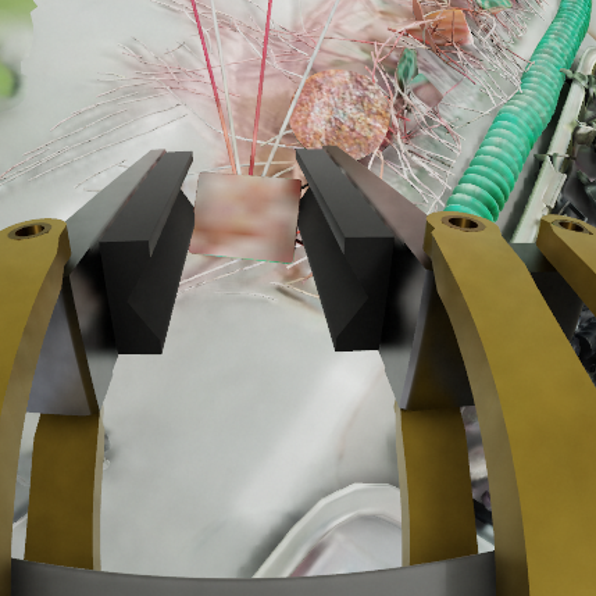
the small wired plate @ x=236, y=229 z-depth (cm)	13
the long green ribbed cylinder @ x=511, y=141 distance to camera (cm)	23
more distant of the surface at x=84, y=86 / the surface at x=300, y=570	surface at x=84, y=86
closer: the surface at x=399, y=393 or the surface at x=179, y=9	surface at x=399, y=393
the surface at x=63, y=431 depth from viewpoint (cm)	6
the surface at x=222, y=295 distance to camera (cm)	22
